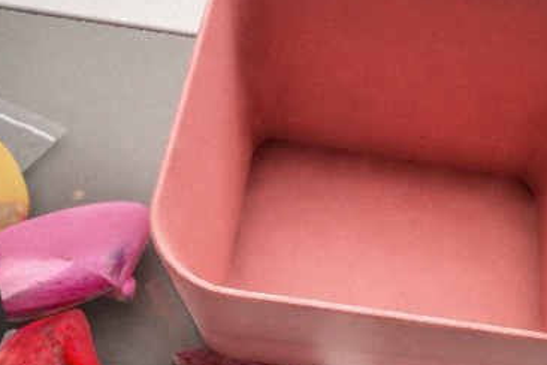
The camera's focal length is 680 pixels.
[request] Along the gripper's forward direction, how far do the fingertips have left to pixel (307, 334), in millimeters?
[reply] 102 millimeters
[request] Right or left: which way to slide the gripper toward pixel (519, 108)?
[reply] right
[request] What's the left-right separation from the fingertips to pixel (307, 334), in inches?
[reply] 0.6 inches to the left
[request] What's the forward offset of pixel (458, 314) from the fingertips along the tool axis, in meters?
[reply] 0.188 meters
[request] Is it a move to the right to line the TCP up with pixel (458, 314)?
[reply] yes
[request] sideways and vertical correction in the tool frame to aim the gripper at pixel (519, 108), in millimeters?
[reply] 73 millimeters to the right, 36 millimeters down
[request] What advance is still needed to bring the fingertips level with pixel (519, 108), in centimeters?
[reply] 22.6 centimeters
